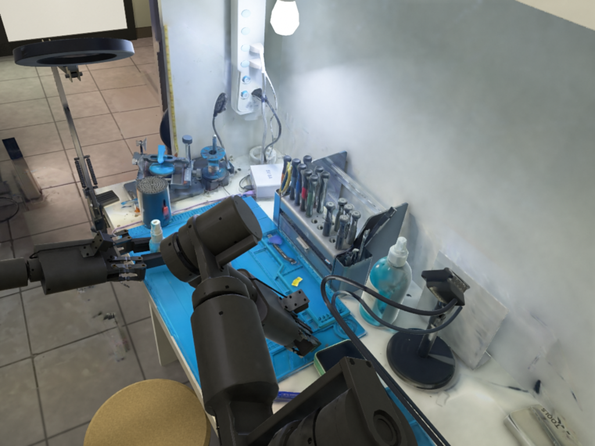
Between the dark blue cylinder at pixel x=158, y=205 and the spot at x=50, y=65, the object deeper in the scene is the dark blue cylinder at pixel x=158, y=205.
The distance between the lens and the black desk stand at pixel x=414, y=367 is 80.4 centimetres.
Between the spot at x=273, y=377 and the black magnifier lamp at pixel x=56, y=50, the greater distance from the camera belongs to the black magnifier lamp at pixel x=56, y=50.
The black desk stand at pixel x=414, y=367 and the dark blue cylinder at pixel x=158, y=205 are 58.5 centimetres apart.
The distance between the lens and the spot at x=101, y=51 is 66.7 centimetres.
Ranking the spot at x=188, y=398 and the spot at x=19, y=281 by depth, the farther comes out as the spot at x=188, y=398.
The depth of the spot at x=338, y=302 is 90.5 centimetres.
